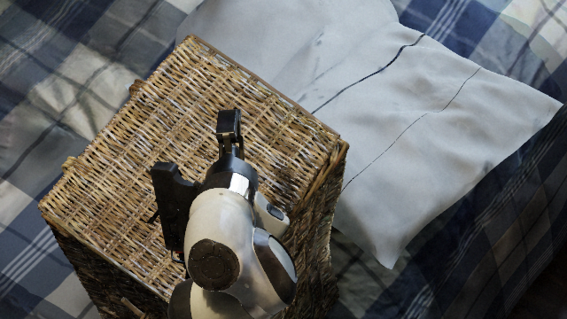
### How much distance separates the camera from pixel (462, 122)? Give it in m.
roughly 3.81 m

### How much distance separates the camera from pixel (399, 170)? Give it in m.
roughly 3.74 m

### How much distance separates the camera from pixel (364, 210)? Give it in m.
roughly 3.68 m

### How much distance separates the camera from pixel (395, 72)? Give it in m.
roughly 3.88 m

